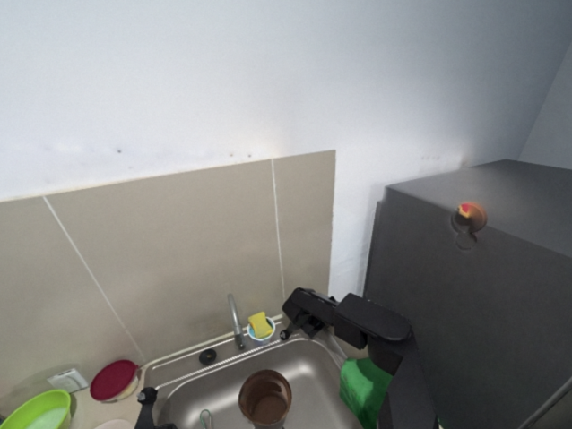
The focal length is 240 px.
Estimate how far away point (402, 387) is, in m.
0.431
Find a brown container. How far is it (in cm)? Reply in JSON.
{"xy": [256, 402], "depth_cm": 80.3}
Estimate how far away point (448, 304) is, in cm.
64.1
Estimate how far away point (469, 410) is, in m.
0.664
